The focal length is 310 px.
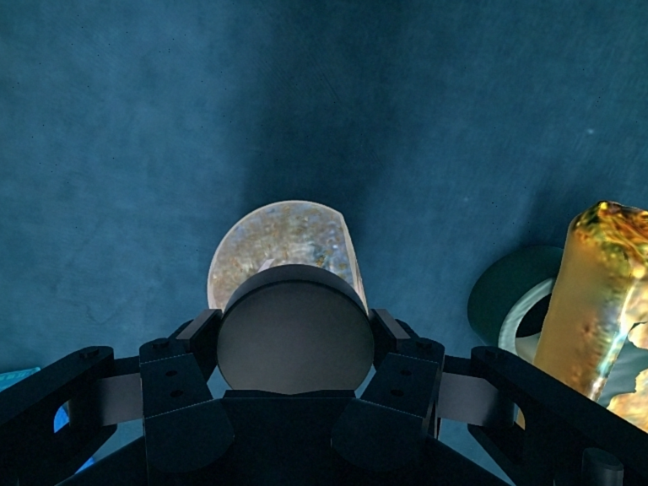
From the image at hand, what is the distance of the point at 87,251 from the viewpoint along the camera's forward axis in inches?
9.29

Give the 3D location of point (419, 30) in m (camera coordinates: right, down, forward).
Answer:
(0.061, -0.137, 0.207)

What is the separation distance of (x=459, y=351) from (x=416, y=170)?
0.561ft

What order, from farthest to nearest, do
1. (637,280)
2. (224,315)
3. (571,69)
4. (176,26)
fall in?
1. (571,69)
2. (176,26)
3. (637,280)
4. (224,315)

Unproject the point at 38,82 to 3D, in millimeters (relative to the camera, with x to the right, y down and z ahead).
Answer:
(-192, -108, 196)

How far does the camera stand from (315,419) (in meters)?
0.06

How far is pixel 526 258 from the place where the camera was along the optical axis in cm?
24.9

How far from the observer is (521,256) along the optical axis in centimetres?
25.4

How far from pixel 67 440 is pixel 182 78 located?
20.7 centimetres

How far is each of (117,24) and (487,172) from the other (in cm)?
27.1

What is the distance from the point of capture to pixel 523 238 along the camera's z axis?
261mm

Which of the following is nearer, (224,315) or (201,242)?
(224,315)

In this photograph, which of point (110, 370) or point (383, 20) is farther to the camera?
point (383, 20)

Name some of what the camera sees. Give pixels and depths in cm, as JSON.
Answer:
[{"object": "golden snack package", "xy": [637, 272], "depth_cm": 17.3}, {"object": "green rectangle", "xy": [621, 370], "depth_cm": 18.9}]

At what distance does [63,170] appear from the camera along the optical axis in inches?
8.48

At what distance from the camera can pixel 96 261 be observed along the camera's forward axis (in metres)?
0.24

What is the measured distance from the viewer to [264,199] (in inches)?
9.22

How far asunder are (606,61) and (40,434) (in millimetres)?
337
